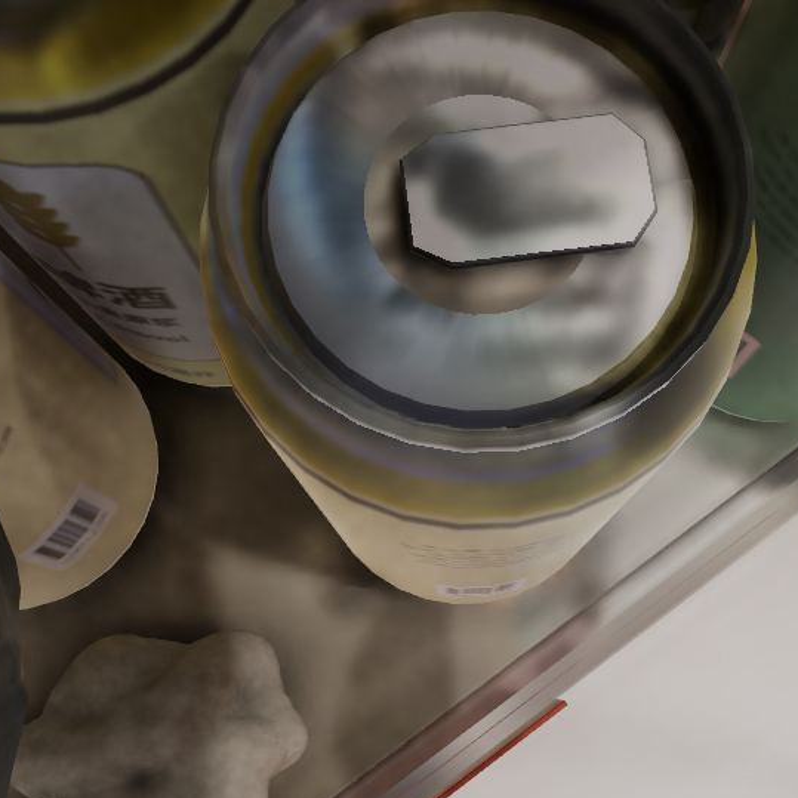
Along the gripper's pointing direction, the surface at (416,116) lies ahead of the fingertips by 43 millimetres.
The TCP must translate sideways to align with the surface at (662,191), by 24 millimetres right.
The axial distance from the jaws to the surface at (695,150) is 43 millimetres.
The surface at (662,191) is at a depth of 119 millimetres.
The lateral move that lines the hand up with the surface at (416,116) is 2 millimetres left.
